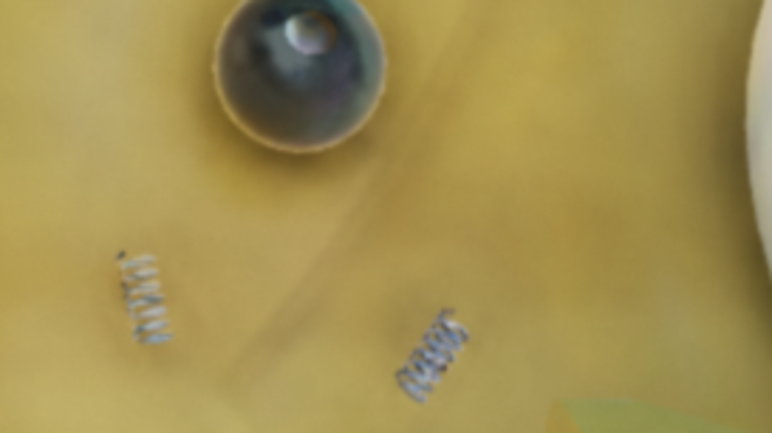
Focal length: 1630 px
Please work out how wide the round dark bead is.
A) 18 millimeters B) 31 millimeters
Answer:
A
